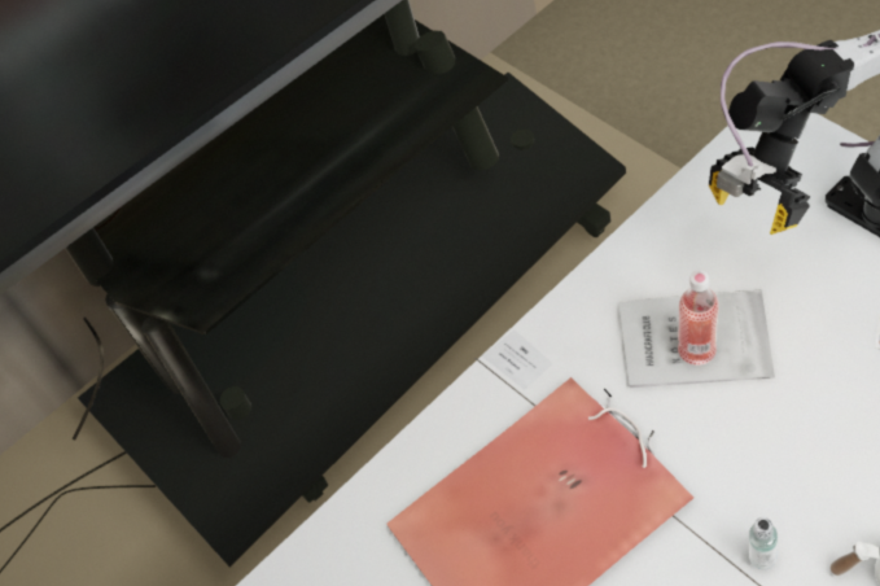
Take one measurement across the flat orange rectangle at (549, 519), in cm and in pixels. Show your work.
Physical size ≈ 28.8 cm
Opposite edges: (489, 443), (597, 579)
Size in the image = √((597 − 489)² + (579 − 443)²) = 174 px
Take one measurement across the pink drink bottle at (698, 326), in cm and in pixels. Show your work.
Physical size ≈ 5.9 cm
Opposite edges: (679, 325), (716, 327)
Size in the image = √((716 − 679)² + (327 − 325)²) = 37 px
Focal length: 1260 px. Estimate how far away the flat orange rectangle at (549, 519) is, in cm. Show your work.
Depth = focal length × physical size ÷ size in the image = 1260 × 28.8 ÷ 174 = 208.6 cm
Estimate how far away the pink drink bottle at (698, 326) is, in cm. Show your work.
Depth = focal length × physical size ÷ size in the image = 1260 × 5.9 ÷ 37 = 200.9 cm
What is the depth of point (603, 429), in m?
2.044
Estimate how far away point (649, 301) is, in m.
2.192
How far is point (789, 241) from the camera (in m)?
2.236
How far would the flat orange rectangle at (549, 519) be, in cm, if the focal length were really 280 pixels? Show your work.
Depth = focal length × physical size ÷ size in the image = 280 × 28.8 ÷ 174 = 46.3 cm
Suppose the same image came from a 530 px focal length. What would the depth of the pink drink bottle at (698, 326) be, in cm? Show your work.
Depth = focal length × physical size ÷ size in the image = 530 × 5.9 ÷ 37 = 84.5 cm
